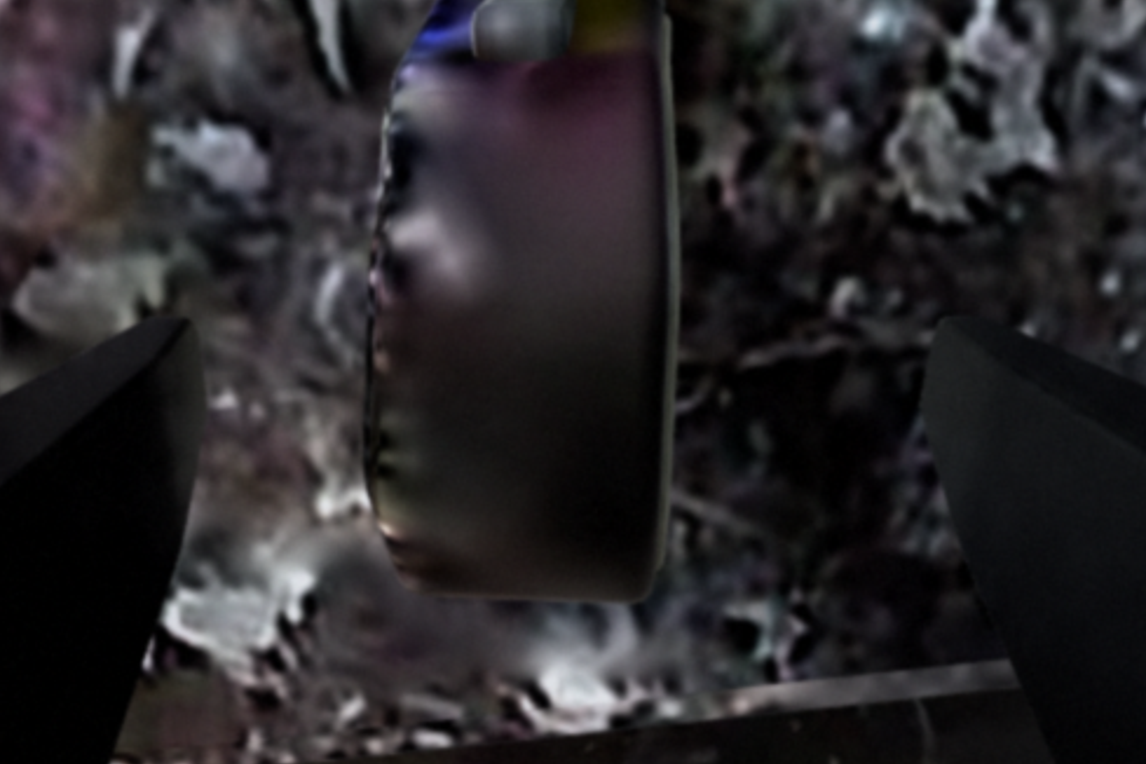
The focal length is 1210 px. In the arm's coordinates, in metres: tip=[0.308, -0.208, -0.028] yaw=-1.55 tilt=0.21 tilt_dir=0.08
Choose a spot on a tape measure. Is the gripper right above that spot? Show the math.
Tape measure: pixel (479, 268)
Where the gripper would land: (562, 356)
Offset right in the picture ~ -0.008 m
Offset up in the picture ~ 0.008 m
Picture right, in the arm's axes = (cos(yaw), sin(yaw)) = (cos(-1.55), sin(-1.55)) = (0.021, -1.000)
Picture up, in the arm's axes = (-sin(yaw), cos(yaw)) = (1.000, 0.021)
Move = offset right * picture right + offset up * picture up = -0.008 * (0.021, -1.000) + 0.008 * (1.000, 0.021) = (0.008, 0.008) m
New position = tip + move = (0.308, -0.208) + (0.008, 0.008) = (0.316, -0.200) m
Distance to move = sqrt(0.008**2 + 0.008**2) = 0.011 m
Lined up (within 0.02 m)? 0.011 < 0.02, so yes
